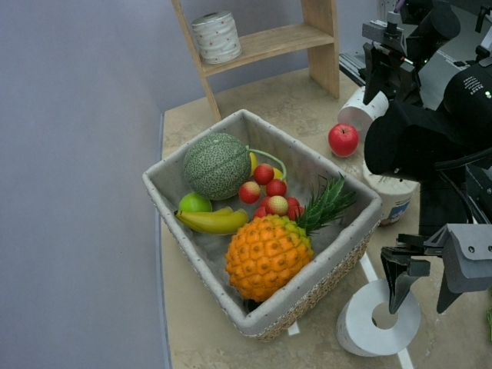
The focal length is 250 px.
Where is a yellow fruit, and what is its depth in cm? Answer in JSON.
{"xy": [220, 222], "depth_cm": 40.1}
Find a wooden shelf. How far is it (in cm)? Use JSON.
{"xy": [254, 46], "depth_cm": 64.2}
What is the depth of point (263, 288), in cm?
29.7
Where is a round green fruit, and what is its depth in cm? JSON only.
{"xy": [224, 159], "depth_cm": 40.7}
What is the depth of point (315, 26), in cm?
66.2
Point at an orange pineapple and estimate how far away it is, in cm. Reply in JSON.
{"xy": [263, 264], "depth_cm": 29.0}
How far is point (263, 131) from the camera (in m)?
0.478
